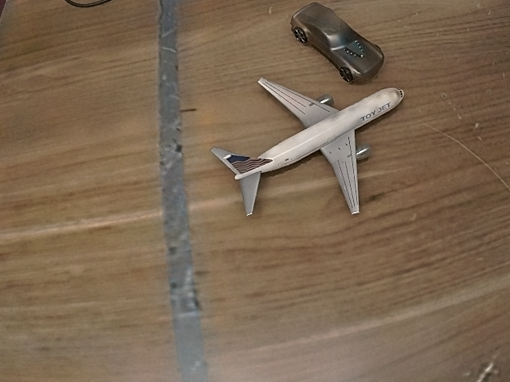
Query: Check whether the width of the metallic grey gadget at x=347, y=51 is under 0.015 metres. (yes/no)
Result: no
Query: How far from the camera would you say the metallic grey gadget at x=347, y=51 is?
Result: The metallic grey gadget at x=347, y=51 sits about 0.341 metres away.
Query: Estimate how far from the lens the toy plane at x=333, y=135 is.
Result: Around 0.302 metres.
